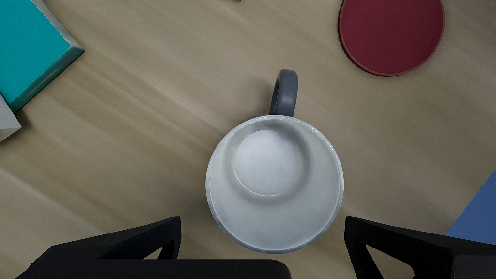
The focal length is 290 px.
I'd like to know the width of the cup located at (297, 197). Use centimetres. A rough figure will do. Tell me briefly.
The breadth of the cup located at (297, 197) is about 8 centimeters.
